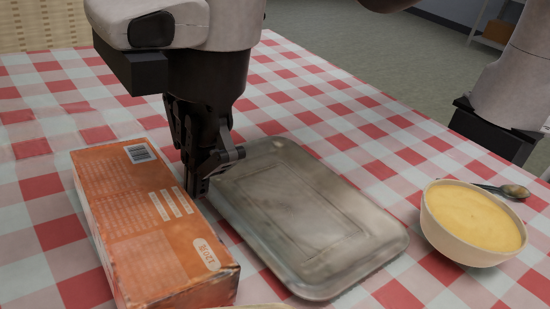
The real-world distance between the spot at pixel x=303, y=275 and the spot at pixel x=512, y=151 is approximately 0.573 meters.
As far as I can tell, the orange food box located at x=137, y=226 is 0.362 meters from the camera.
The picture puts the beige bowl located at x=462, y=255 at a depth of 0.418 meters.
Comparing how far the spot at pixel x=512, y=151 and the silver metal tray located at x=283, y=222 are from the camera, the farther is the spot at pixel x=512, y=151.
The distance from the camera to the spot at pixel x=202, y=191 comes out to 0.409 meters.
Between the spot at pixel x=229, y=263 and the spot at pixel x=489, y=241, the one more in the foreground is the spot at pixel x=229, y=263.
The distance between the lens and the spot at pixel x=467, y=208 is 0.459 meters.
